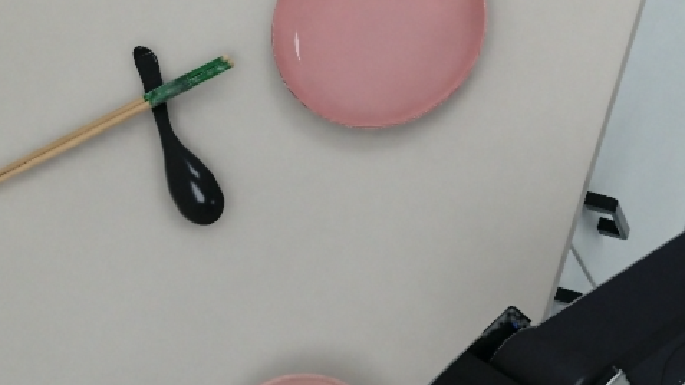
How far off is the wooden chopsticks at (208, 73) from the black spoon at (190, 184)?
1: 0.09 m
2: 0.03 m
3: 0.06 m
4: 0.04 m
=> 1: 0.09 m
Could you estimate how far the pink plate at (378, 29) is from the camera?
1: 0.95 m
2: 1.39 m
=> 2: 1.39 m
Length of the straight line joining the pink plate at (378, 29) and the spot at (161, 362)?
1: 0.09 m
2: 0.58 m
3: 0.16 m
4: 0.31 m
=> 4: 0.31 m
depth of the wooden chopsticks at (208, 73)
1: 0.93 m
2: 1.39 m
=> 2: 1.39 m
Say how far the spot at (441, 111) is from the spot at (682, 160).
1: 0.57 m
2: 1.14 m
=> 1: 0.57 m
The spot at (239, 165) is how far from the spot at (16, 114)?
1: 0.20 m
2: 0.45 m
=> 1: 0.20 m
